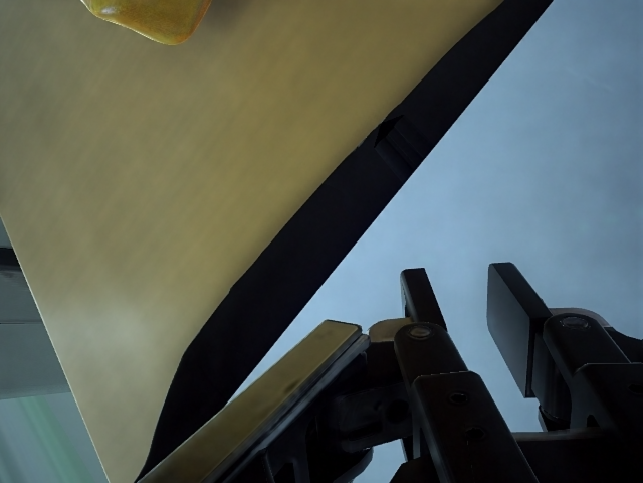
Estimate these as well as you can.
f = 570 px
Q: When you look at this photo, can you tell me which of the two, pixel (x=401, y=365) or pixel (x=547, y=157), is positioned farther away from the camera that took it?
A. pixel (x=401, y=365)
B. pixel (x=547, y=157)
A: B
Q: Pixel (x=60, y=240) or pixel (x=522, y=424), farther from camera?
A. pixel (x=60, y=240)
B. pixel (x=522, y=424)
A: A
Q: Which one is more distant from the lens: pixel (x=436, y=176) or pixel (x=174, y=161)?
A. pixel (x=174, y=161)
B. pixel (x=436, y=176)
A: A
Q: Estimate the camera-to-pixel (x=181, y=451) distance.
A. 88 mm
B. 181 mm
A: A
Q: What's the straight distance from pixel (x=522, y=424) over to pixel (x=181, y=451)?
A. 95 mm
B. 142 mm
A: B
